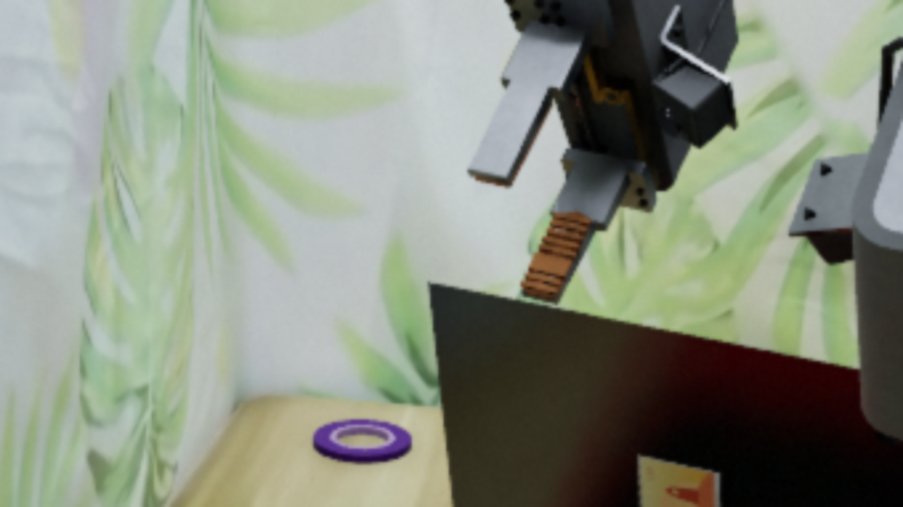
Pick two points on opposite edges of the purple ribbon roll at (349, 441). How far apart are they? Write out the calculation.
Physical span: about 6.8 cm
Opposite edges: (314, 441), (410, 441)
Span in the image = 410 - 314 = 96 px
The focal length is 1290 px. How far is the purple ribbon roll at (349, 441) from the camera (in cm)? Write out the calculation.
Distance = focal length * physical span / span in the image = 1290 * 6.8 / 96 = 91.4 cm
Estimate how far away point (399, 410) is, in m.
0.999
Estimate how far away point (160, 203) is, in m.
0.761
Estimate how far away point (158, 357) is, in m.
0.759
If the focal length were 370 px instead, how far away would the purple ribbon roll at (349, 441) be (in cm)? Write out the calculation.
Distance = focal length * physical span / span in the image = 370 * 6.8 / 96 = 26.2 cm
